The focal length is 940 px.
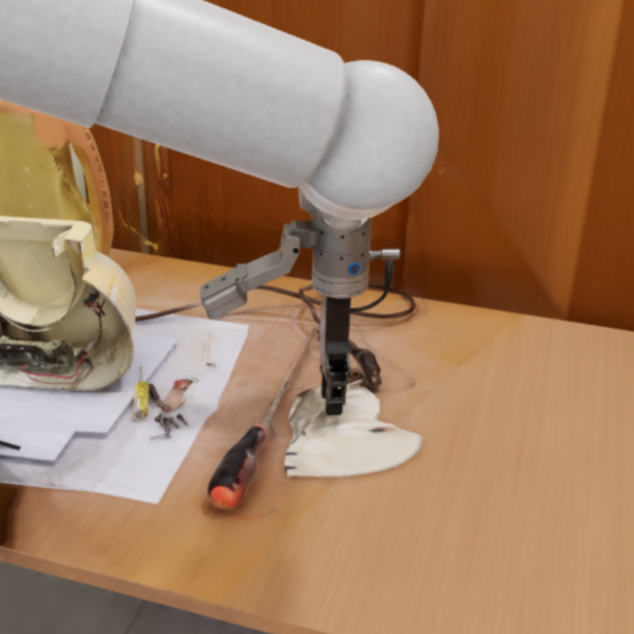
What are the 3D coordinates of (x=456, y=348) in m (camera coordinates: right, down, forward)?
(0.172, 0.038, 1.163)

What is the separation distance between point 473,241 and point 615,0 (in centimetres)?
35.2

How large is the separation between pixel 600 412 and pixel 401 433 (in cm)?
23.3

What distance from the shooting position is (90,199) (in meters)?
1.241

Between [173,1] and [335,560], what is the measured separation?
1.708 ft

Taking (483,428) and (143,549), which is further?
(483,428)

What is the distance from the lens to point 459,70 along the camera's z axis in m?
1.175

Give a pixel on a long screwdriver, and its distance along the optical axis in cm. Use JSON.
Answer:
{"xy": [229, 475], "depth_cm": 88.2}

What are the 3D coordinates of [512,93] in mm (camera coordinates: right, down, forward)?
(243, -278, 1171)

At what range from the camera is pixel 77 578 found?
2.729ft

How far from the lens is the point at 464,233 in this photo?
1276 millimetres

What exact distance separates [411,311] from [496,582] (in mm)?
467

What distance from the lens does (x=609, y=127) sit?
3.796ft

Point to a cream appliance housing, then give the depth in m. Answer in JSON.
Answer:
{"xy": [6, 295], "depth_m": 1.087}

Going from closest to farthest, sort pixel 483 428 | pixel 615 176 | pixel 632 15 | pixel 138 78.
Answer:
pixel 138 78 < pixel 483 428 < pixel 632 15 < pixel 615 176

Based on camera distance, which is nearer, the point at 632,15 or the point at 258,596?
the point at 258,596

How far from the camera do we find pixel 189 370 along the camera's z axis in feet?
3.607

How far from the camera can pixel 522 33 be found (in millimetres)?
1134

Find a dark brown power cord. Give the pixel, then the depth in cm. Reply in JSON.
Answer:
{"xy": [365, 365], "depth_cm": 105.9}

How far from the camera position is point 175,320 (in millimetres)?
1202
